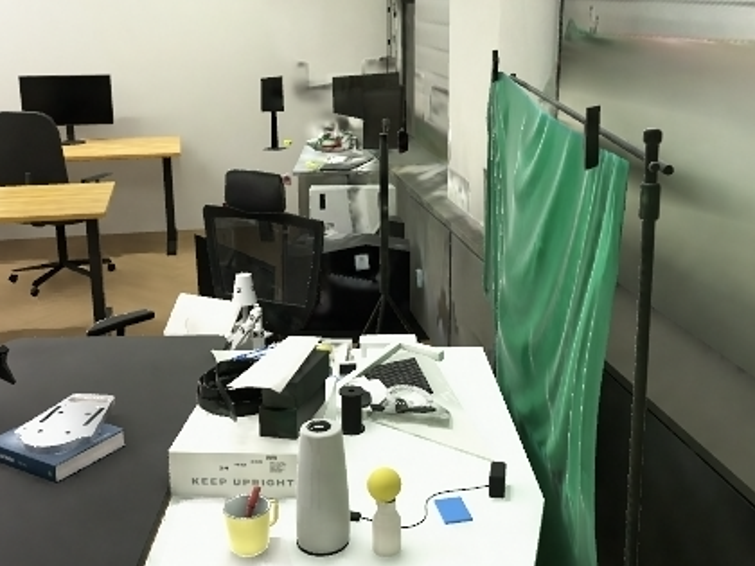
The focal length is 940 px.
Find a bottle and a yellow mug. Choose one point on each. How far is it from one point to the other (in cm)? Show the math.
Bottle: pixel (389, 530), depth ~ 188.6 cm
Yellow mug: pixel (243, 532), depth ~ 187.2 cm
Gap across the image ~ 28.9 cm
Depth gap = 188.6 - 187.2 = 1.4 cm
Total distance = sqrt(gap across the image**2 + depth gap**2) = sqrt(28.9**2 + 1.4**2) = 28.9 cm
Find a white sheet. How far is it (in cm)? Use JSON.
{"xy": [290, 351], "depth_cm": 227.1}
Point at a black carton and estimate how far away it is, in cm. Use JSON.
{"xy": [315, 371], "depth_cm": 222.2}
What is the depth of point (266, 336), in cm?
367.6
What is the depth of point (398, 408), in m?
2.47
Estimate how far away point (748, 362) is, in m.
2.69
